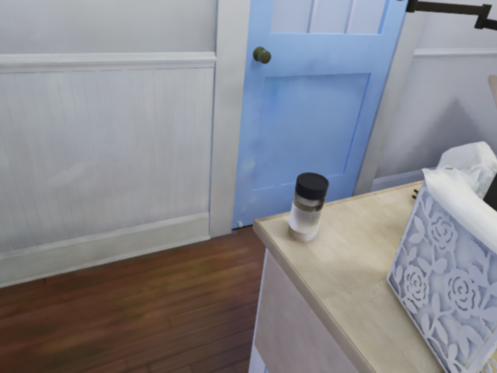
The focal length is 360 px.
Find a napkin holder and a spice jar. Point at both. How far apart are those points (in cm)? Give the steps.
Napkin holder: at (439, 265), depth ≈ 39.4 cm
Spice jar: at (302, 228), depth ≈ 54.2 cm
Difference across the image ≈ 12.9 cm
Depth difference = 54.2 - 39.4 = 14.8 cm
Straight-line distance = sqrt(difference across the image^2 + depth difference^2) = sqrt(12.9^2 + 14.8^2) = 19.6 cm
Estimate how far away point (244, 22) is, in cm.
138.8
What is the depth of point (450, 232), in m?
0.378
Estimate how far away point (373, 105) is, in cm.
192.7
